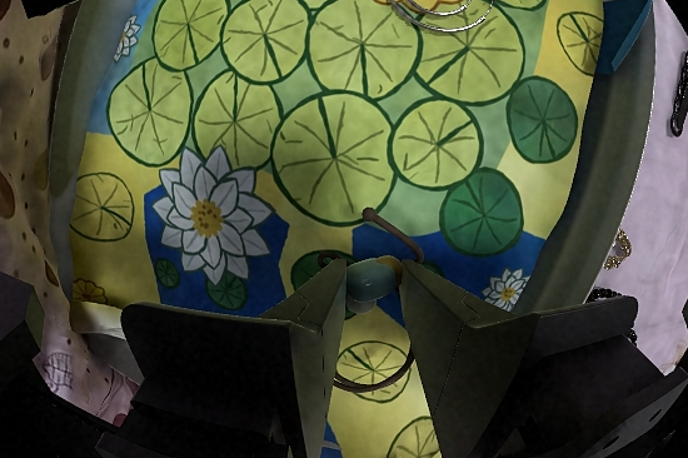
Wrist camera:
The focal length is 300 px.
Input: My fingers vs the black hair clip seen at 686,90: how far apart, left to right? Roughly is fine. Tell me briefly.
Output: It comes to 8 inches right.
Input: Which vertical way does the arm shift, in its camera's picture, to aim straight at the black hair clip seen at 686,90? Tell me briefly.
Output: Go up to aim at the black hair clip seen at 686,90.
